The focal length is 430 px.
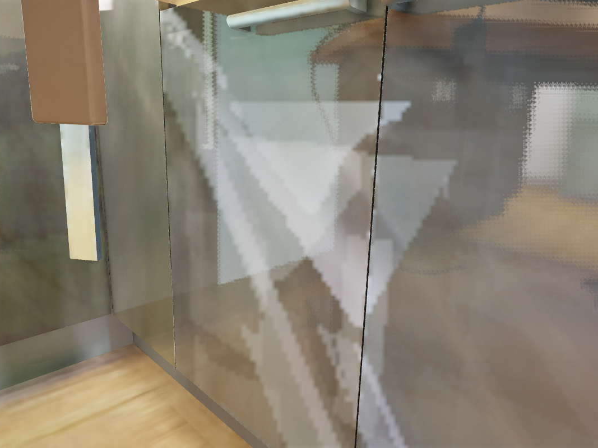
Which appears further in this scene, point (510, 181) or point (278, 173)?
point (278, 173)

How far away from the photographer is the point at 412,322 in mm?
395

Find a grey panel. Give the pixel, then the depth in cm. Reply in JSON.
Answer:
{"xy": [257, 144], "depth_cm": 51.7}

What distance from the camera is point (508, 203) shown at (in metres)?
0.32

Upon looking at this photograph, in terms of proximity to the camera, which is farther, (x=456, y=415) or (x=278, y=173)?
(x=278, y=173)

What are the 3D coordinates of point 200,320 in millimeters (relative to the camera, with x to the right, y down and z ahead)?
(-157, 153, 685)

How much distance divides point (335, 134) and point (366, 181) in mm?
60

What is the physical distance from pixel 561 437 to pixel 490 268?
0.13 metres

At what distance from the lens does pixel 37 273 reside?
33.40 inches

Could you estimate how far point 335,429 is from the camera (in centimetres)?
49.3

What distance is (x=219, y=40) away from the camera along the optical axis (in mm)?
539

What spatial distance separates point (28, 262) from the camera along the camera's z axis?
2.738ft

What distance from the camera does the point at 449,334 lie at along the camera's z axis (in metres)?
0.37

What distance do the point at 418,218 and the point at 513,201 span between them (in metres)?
0.08

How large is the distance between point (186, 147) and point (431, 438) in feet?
1.60

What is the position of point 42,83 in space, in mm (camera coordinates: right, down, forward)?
(-138, -76, 234)

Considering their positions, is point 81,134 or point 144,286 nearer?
point 81,134

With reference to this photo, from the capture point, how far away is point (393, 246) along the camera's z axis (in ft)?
1.30
